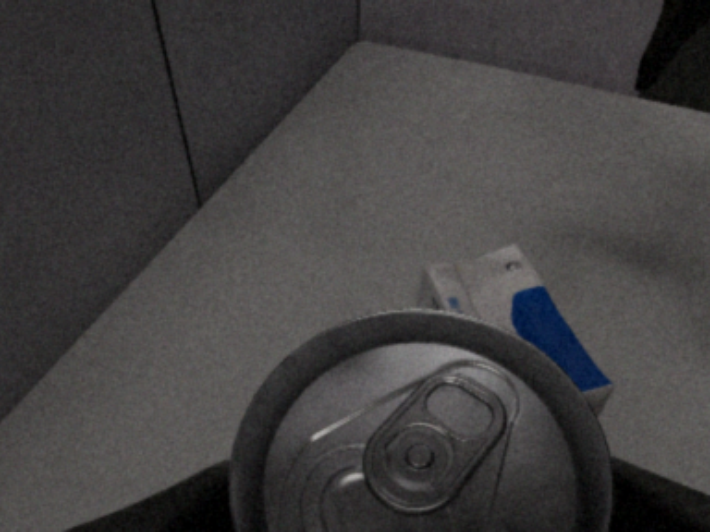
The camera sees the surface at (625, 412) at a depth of 38.9 cm.
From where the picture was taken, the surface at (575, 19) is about 67.0 cm away.
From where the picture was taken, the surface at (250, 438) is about 8.5 cm away.
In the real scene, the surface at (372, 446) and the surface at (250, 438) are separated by 1.8 cm, point to point.
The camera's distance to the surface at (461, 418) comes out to 8.5 cm.
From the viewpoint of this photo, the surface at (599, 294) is 46.6 cm away.
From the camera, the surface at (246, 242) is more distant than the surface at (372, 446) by 42.5 cm.
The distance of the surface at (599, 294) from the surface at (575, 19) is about 39.1 cm.
